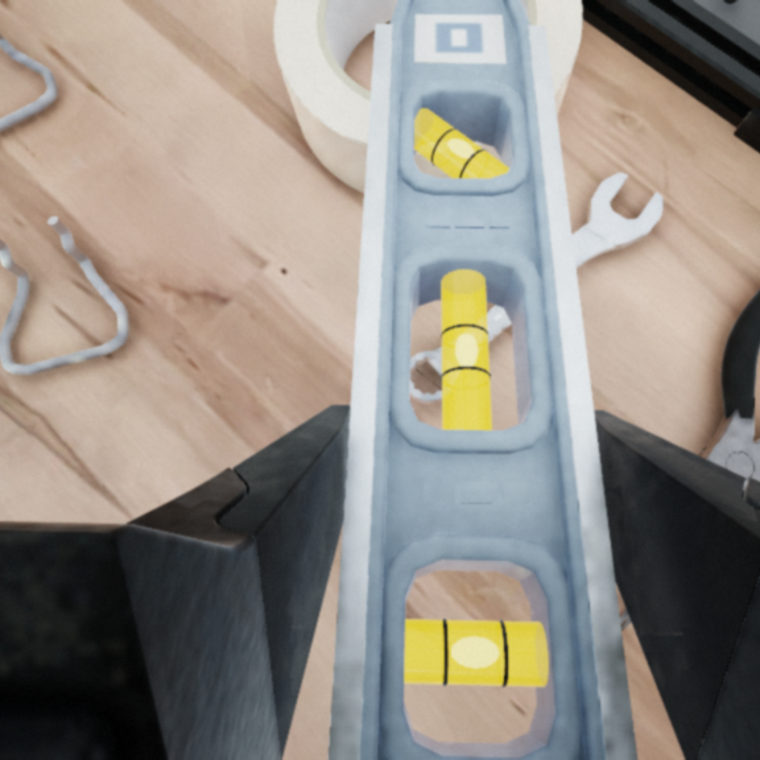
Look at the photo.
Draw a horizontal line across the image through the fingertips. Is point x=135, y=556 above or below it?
Point x=135, y=556 appears below the fingertips in the image.
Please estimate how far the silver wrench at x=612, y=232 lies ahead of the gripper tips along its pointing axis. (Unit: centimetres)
13.7 cm forward.
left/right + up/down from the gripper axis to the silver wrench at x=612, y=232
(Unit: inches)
It's 2.7 in right and 0.6 in up in the gripper's frame.
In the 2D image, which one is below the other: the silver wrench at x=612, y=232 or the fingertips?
The fingertips appear below the silver wrench at x=612, y=232 in the 2D image.
